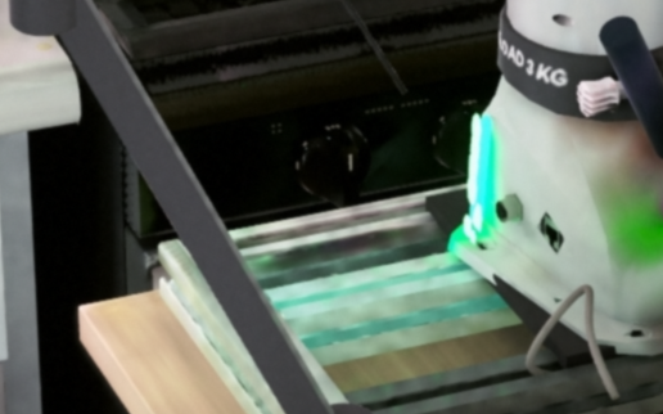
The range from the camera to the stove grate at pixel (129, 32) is 2.38 m.
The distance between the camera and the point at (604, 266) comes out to 2.13 m.
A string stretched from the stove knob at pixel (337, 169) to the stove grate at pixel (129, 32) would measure 0.16 m.
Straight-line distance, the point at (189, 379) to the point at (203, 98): 0.27 m.
